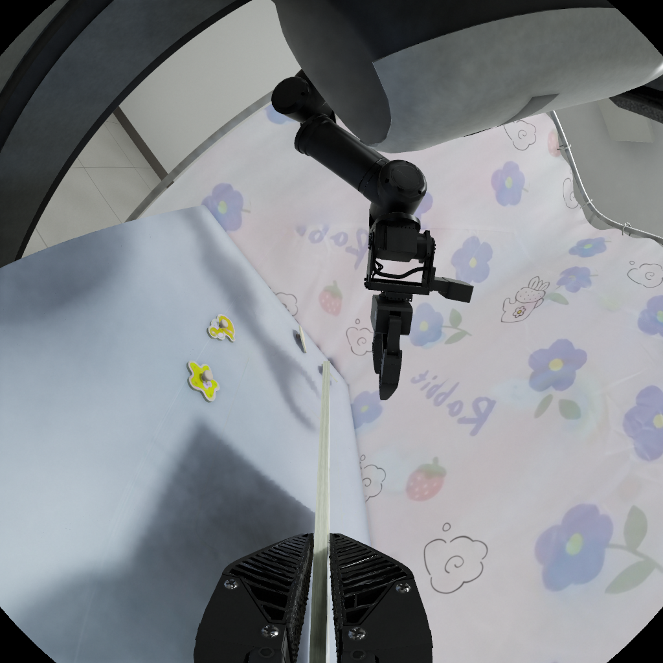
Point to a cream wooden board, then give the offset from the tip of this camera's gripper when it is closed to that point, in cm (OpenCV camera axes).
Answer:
(320,586), offset (0.0, -0.3, -3.5)

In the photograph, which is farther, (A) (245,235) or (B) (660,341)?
(A) (245,235)

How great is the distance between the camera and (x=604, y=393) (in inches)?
12.08

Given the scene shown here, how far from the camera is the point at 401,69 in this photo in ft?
0.302

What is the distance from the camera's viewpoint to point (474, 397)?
509 mm

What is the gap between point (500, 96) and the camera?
9.7 cm

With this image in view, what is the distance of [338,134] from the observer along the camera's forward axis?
1.330 feet

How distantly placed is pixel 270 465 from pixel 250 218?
517mm

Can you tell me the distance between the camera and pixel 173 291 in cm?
35.0

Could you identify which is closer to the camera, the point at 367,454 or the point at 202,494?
the point at 202,494

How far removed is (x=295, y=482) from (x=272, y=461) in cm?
4.8

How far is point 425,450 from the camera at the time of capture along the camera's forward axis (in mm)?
500

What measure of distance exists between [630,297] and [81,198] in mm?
2107

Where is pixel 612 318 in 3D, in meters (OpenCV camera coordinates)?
(0.512, -0.024, 0.370)

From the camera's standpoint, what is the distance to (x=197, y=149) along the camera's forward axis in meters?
0.576

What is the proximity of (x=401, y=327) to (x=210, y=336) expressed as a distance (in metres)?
0.276

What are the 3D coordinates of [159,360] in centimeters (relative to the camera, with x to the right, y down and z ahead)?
(-17.8, 3.0, 27.1)

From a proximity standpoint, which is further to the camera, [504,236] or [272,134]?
[504,236]
